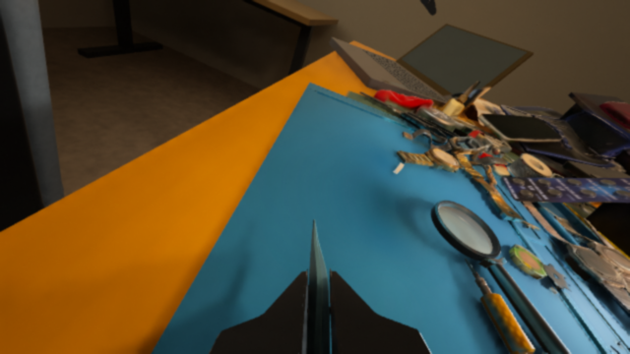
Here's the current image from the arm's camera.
which nearer the spot at pixel column 355, row 248 vs the black magnifying glass at column 459, row 224 = the spot at pixel column 355, row 248
the gold watch band at column 508, row 211 observed depth = 23 cm
the smartphone at column 510, row 131 range from camera = 43 cm
the spot at pixel column 178, row 124 camera distance = 139 cm
sensor-to-yellow precision screwdriver at column 511, row 328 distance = 12 cm
closer to camera (the spot at pixel column 139, row 277 vs the spot at pixel column 39, row 118) = the spot at pixel column 139, row 277
camera-nearest of the spot at pixel column 115, row 141 and the spot at pixel column 474, row 95 = the spot at pixel column 474, row 95
